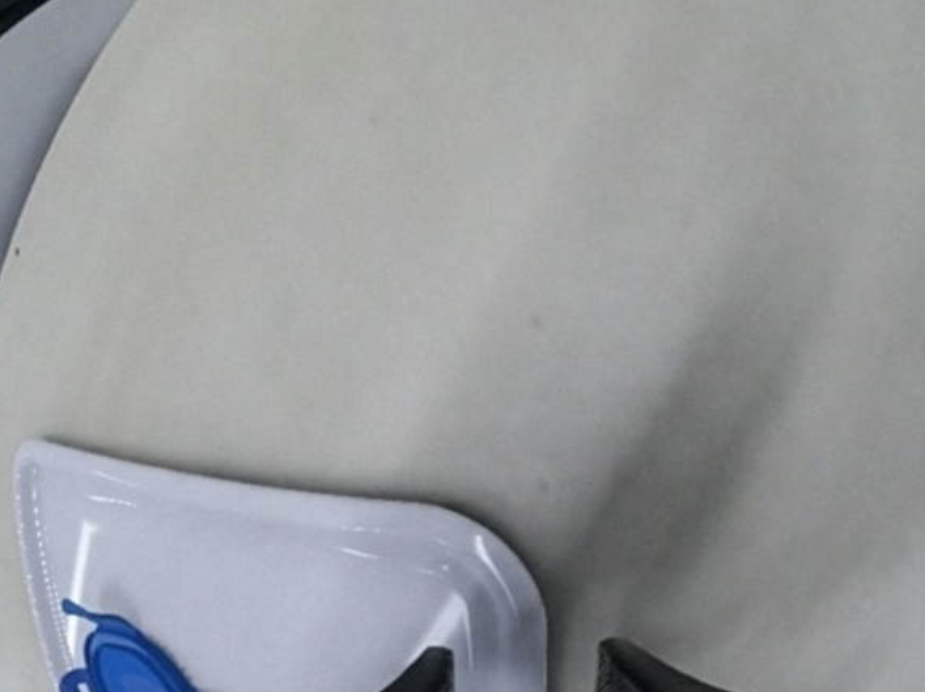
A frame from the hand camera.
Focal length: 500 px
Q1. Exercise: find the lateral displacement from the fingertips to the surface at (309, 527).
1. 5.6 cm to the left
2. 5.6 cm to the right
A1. 1

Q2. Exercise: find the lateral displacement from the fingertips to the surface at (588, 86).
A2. 1.9 cm to the right

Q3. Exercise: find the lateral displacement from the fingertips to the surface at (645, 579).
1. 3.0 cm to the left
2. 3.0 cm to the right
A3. 2

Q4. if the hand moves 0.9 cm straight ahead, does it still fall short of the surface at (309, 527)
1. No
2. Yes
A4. 2

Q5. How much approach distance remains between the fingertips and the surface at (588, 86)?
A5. 1.2 cm

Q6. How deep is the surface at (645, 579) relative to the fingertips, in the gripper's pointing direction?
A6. 1.1 cm

